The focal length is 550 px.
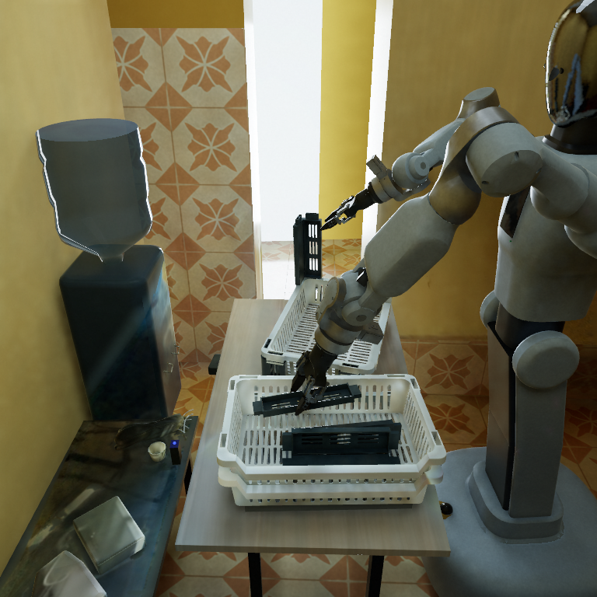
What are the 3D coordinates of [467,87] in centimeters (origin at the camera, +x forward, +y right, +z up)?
(187.1, 57.0, 71.2)

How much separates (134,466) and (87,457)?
152 mm

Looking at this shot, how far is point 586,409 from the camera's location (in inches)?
96.27

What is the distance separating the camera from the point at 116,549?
1356 mm

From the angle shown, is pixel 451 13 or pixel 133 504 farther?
pixel 451 13

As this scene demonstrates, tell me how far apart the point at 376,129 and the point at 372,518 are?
5.197 feet

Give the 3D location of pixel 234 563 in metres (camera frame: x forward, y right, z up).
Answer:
(1.804, -0.209, -0.863)

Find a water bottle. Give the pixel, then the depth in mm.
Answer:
[100, 223], 1477 mm

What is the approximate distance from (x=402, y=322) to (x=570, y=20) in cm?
149.1

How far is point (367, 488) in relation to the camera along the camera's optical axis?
3.394 ft

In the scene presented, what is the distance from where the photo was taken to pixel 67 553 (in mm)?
1338

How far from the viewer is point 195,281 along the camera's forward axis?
2.51 m

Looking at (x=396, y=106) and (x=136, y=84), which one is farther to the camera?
(x=136, y=84)

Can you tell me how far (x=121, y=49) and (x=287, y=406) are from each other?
1.57 m

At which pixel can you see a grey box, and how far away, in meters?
(108, 538), 1.382 meters

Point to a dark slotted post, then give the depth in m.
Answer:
[265, 404], 1.193 m

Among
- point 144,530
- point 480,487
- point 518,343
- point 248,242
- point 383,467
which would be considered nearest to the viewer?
point 383,467

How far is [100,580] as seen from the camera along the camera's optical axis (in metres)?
1.32

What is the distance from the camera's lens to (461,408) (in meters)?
2.45

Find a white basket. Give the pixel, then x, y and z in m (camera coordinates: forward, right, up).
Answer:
(235, 425), at (1.150, -0.130, -0.264)

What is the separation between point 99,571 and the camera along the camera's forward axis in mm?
1331
